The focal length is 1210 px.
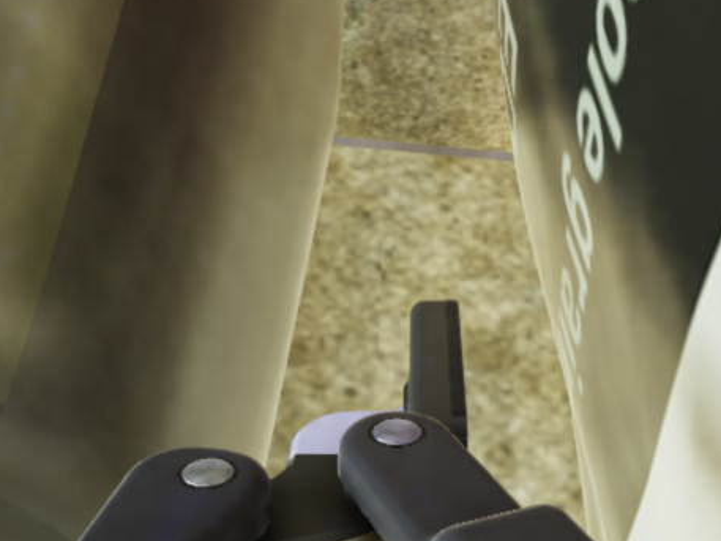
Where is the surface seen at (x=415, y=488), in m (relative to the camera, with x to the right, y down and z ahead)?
(0.005, 0.020, 0.111)

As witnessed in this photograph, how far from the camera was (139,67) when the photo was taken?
0.831 feet

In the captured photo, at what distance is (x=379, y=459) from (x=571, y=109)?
4.26 inches

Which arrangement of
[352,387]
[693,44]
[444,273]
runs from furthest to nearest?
[444,273] > [352,387] > [693,44]

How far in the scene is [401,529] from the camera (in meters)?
0.107

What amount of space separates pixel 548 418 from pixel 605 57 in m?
0.379

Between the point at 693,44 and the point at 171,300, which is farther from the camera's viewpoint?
the point at 171,300

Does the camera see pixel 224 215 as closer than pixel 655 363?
No

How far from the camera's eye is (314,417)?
536 mm

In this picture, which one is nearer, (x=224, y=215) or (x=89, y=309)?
(x=89, y=309)

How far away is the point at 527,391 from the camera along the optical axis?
1.814ft

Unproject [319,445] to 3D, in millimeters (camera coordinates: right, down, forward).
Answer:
(-4, 19, 132)

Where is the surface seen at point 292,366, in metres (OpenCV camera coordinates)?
(-0.031, 0.043, 0.549)

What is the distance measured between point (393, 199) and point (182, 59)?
1.137 feet

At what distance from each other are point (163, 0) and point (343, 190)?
34.7 cm

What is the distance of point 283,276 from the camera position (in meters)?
0.352

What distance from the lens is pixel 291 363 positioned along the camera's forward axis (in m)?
0.550

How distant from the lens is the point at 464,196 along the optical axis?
614mm

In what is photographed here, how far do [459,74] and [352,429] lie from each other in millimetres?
471

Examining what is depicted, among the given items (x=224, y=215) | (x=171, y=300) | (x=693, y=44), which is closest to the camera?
(x=693, y=44)

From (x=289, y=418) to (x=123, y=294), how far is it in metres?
0.304

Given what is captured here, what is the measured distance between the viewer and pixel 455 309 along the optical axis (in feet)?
0.516

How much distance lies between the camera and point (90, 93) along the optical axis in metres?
0.240
